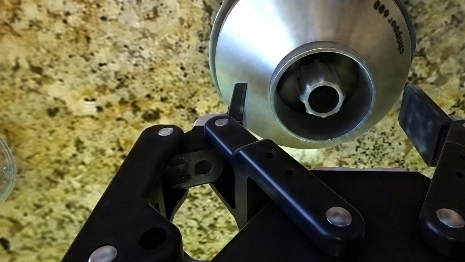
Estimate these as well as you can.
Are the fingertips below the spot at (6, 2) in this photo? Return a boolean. True.
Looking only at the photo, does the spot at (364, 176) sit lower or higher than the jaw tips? The spot at (364, 176) is lower in the photo.
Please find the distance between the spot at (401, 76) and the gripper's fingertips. The spot at (401, 76) is 6.6 cm away.
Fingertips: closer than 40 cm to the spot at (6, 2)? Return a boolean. true
